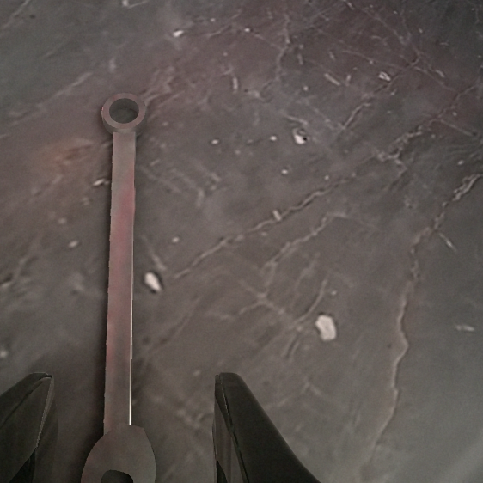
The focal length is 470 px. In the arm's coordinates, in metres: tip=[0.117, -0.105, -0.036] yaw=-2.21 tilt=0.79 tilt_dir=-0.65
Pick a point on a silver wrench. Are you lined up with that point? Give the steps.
Silver wrench: at (121, 449)
Where the gripper would land, going straight down: (144, 406)
Offset right in the image ≈ -0.006 m
Offset up in the image ≈ -0.012 m
Image right, in the arm's axes = (cos(yaw), sin(yaw)) = (cos(-2.21), sin(-2.21)) = (-0.597, -0.803)
Image up, in the arm's axes = (-sin(yaw), cos(yaw)) = (0.803, -0.597)
Move = offset right * image right + offset up * image up = -0.006 * (-0.597, -0.803) + (-0.012) * (0.803, -0.597) = (-0.006, 0.012) m
Target = tip + move = (0.117, -0.105) + (-0.006, 0.012) = (0.111, -0.093) m
Length of the move = sqrt((-0.006)^2 + 0.012^2) = 0.013 m
Lined up (within 0.02 m)? 0.013 < 0.02, so yes
